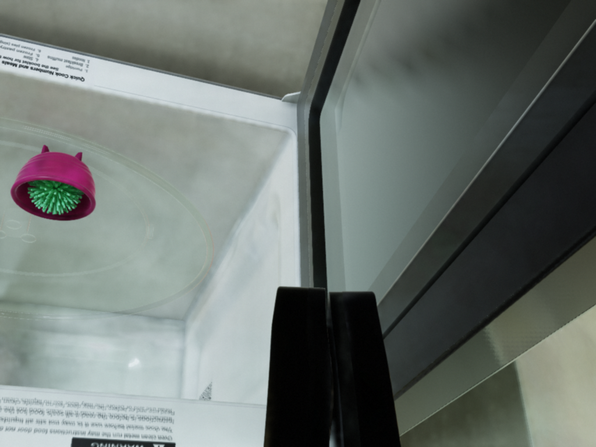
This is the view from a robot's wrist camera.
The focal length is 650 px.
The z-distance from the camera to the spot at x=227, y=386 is 61.9 cm.
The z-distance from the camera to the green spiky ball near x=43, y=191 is 47.0 cm.
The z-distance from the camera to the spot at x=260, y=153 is 52.7 cm.
